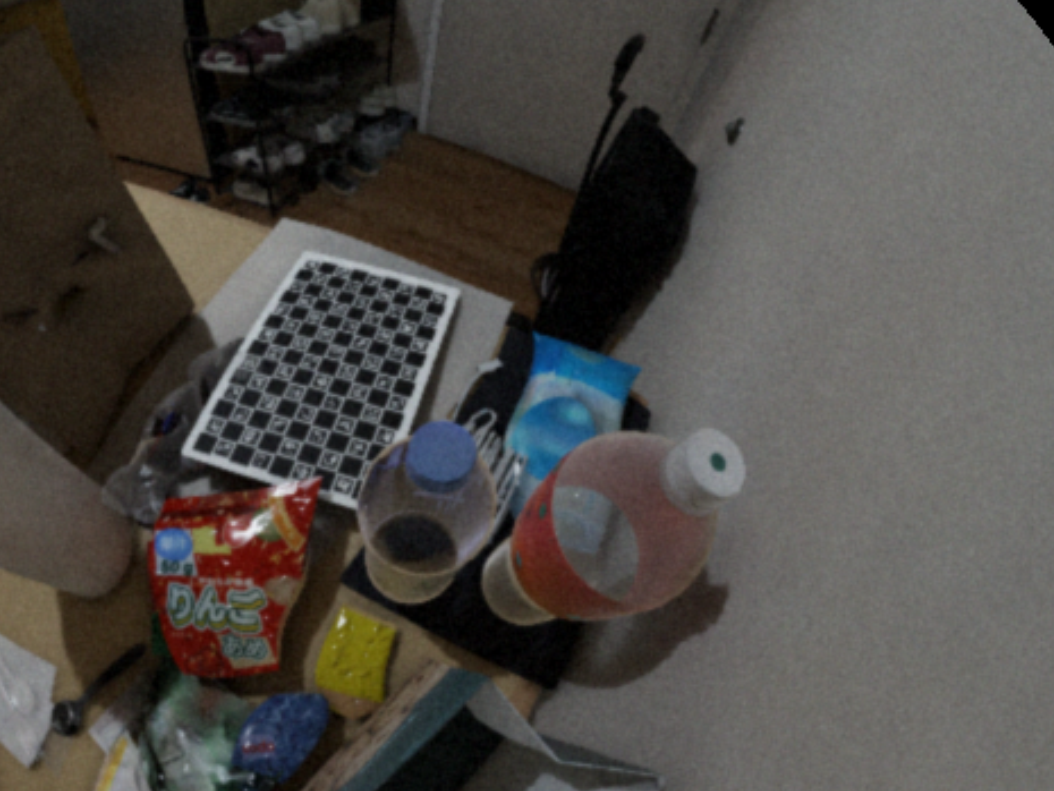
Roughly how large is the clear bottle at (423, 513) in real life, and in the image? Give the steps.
Actual size ~ 8.4 cm
Edge pixels: (365, 545), (493, 476)
Size in the image = sqrt((493 - 365)**2 + (545 - 476)**2) = 145 px
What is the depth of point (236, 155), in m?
1.398
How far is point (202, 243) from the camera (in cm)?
57.2
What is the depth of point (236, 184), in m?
1.541
